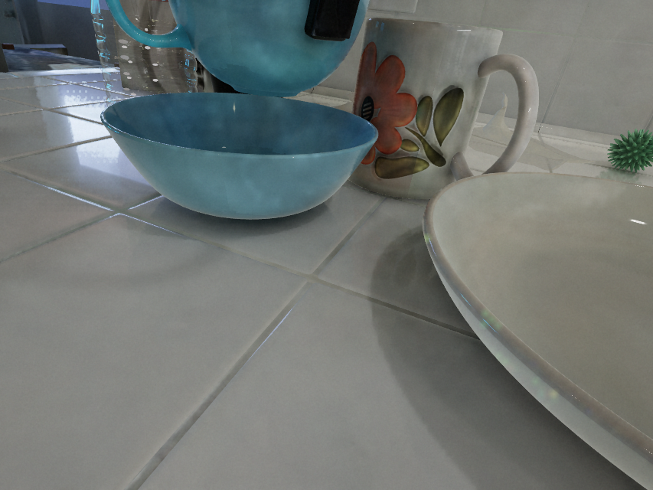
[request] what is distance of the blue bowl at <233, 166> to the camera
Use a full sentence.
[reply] The scene depth at the blue bowl at <233, 166> is 0.150 m.
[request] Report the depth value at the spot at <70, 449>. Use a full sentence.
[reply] The distance between the camera and the spot at <70, 449> comes out to 0.087 m.
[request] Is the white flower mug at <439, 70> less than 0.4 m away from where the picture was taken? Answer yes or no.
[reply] yes
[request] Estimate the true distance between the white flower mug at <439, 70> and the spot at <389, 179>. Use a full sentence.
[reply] Taking depth into account, the white flower mug at <439, 70> and the spot at <389, 179> are 0.068 m apart.
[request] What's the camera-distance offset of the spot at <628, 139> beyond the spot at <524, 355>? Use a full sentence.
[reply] Relative to the spot at <524, 355>, the spot at <628, 139> is further back by 0.285 m.
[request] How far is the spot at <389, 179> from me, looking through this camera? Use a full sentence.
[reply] The scene depth at the spot at <389, 179> is 0.246 m.
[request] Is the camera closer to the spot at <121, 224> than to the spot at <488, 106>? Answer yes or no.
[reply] yes
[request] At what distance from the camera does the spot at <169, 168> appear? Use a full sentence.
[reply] The spot at <169, 168> is at a depth of 0.157 m.
